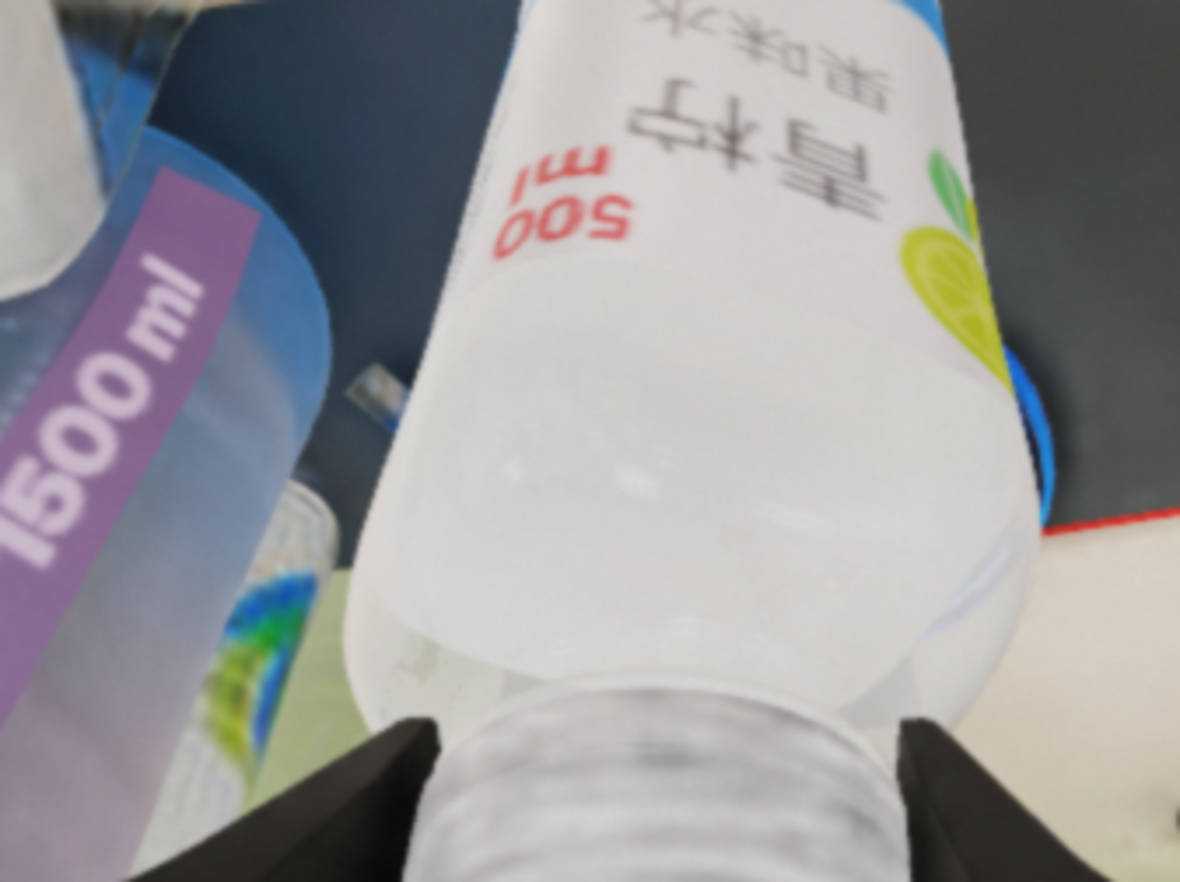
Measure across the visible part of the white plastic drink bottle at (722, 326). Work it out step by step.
Real span ≈ 5.5 cm
Edge pixels: (455, 246), (1021, 417)
Apparent span = √((1021 - 455)² + (417 - 246)²) = 591 px
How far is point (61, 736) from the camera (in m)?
0.23
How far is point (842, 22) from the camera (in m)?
0.17
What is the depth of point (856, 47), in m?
0.17
